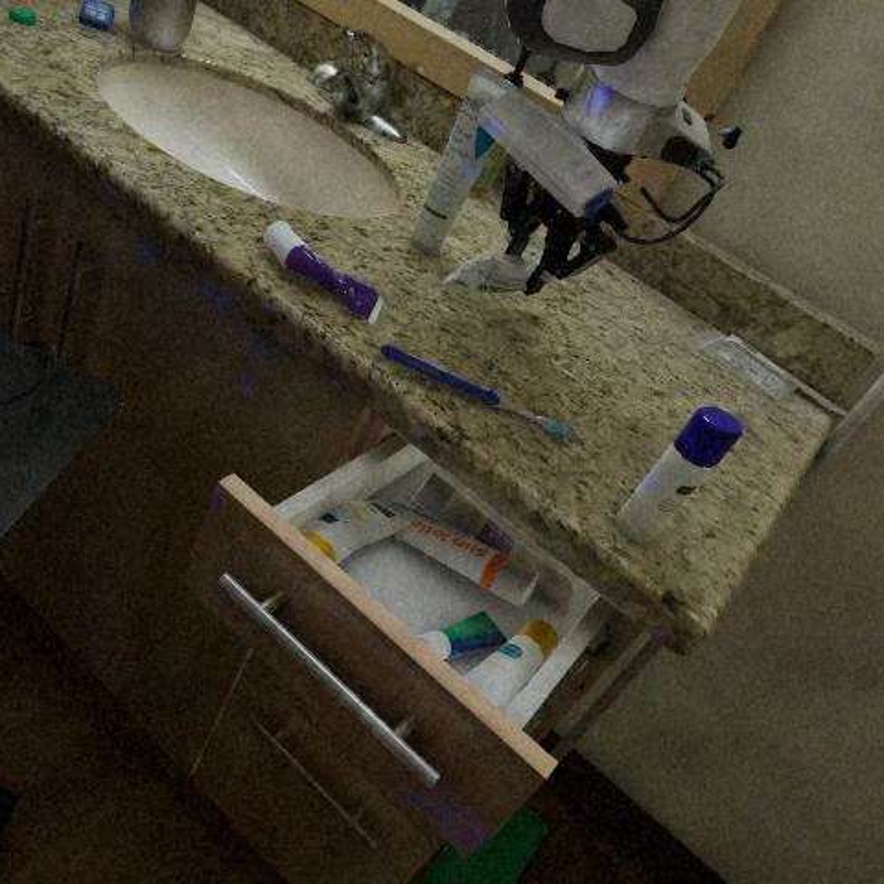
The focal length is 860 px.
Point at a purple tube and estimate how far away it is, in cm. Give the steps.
Location: (360, 299)
Endpoints: (289, 251), (380, 311)
Size in pixels = √((380 − 289)² + (311 − 251)²) = 109 px
Actual size ≈ 10.3 cm
Depth = focal length × actual size ÷ size in pixels = 860 × 10.3 ÷ 109 = 81.3 cm
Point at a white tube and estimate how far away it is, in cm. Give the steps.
Location: (337, 529)
Endpoints: (347, 501), (370, 543)
Size in pixels = √((370 − 347)² + (543 − 501)²) = 48 px
Actual size ≈ 4.1 cm
Depth = focal length × actual size ÷ size in pixels = 860 × 4.1 ÷ 48 = 73.5 cm
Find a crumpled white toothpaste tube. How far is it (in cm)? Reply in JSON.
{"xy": [492, 266], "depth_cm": 83.8}
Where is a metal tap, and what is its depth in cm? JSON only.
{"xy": [365, 89], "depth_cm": 118.3}
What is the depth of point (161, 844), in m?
1.221
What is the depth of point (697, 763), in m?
1.330
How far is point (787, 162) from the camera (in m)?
0.994
